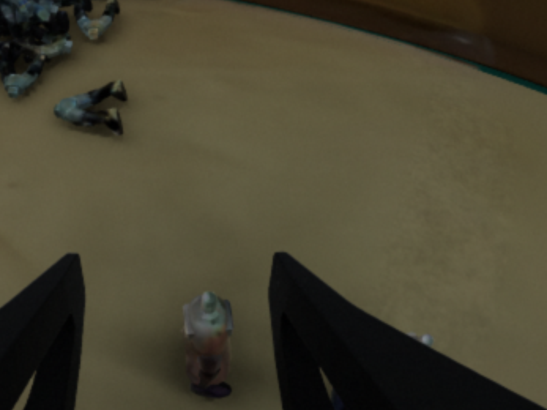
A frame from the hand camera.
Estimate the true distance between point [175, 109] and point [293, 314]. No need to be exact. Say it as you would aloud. Twenty-two centimetres
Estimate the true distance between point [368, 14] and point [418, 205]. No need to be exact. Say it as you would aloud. Twenty centimetres
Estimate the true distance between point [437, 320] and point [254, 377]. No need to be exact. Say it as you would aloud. Ten centimetres
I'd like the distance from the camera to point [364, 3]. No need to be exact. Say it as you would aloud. Forty centimetres
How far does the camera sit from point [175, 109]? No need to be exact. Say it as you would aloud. Twenty-nine centimetres
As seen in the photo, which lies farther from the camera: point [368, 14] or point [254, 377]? Point [368, 14]
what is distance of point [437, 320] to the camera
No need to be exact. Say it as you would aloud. Twenty-three centimetres
